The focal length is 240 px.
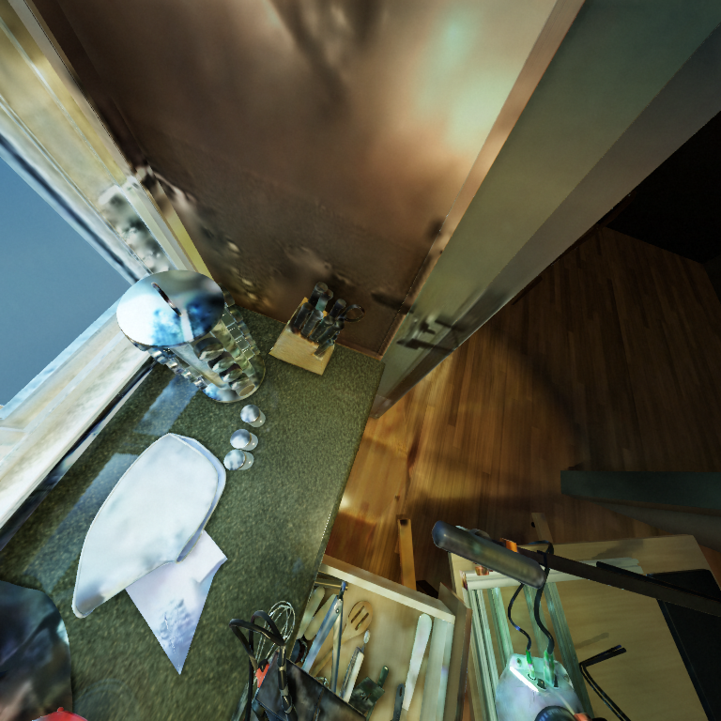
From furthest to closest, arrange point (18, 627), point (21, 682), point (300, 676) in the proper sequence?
point (18, 627)
point (21, 682)
point (300, 676)

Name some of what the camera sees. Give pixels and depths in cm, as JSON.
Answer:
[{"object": "knife block", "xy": [299, 338], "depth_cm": 57.2}, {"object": "open wooden drawer", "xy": [451, 667], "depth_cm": 58.5}, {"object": "flat white slab", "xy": [132, 520], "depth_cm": 52.2}, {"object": "white paper", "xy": [171, 606], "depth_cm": 49.3}, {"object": "dark turner", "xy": [358, 703], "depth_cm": 58.3}, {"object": "wooden slotted spoon", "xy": [349, 633], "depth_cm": 62.9}]

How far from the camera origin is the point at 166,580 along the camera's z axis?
508 mm

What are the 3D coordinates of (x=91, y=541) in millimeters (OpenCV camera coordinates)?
(-548, 368, 485)

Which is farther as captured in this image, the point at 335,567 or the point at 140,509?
the point at 335,567

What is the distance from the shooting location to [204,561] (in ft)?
1.736

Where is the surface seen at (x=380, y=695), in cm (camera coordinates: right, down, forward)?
(4.8, 80.4, 57.2)

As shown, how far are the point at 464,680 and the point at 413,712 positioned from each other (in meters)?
0.185

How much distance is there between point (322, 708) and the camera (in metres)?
0.288

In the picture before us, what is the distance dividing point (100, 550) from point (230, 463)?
282 mm

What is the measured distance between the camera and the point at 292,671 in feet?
0.982

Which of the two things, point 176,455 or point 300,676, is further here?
point 176,455

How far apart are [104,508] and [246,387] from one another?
14.69 inches

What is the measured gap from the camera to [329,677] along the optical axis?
601 millimetres

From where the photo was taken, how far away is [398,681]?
617 millimetres

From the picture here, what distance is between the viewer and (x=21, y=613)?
17.76 inches

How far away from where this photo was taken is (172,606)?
49.4 centimetres

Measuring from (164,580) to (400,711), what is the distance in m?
0.655
